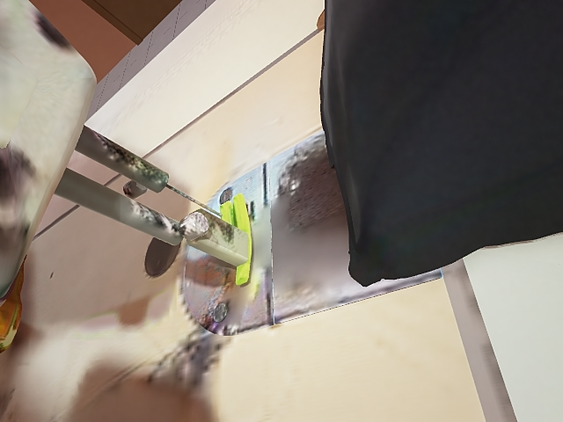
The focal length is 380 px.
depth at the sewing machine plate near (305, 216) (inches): 4.7
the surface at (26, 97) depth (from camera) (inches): 2.6
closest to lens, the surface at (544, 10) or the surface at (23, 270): surface at (544, 10)
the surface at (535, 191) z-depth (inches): 2.9
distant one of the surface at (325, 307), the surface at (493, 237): surface at (325, 307)
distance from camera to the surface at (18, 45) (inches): 2.7
